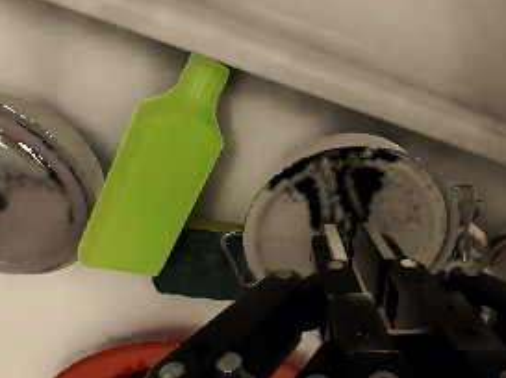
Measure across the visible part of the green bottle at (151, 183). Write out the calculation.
Actual size ≈ 4.1 cm
Edges: (111, 167), (194, 202)
Size in the image = √((194 - 111)² + (202 - 167)²) = 90 px
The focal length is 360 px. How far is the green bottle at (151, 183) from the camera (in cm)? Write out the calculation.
Depth = focal length · actual size / size in the image = 360 · 4.1 / 90 = 16.4 cm
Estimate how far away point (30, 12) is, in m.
0.16
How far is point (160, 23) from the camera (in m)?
0.13
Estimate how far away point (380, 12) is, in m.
0.15
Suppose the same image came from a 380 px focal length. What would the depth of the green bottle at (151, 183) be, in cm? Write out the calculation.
Depth = focal length · actual size / size in the image = 380 · 4.1 / 90 = 17.3 cm
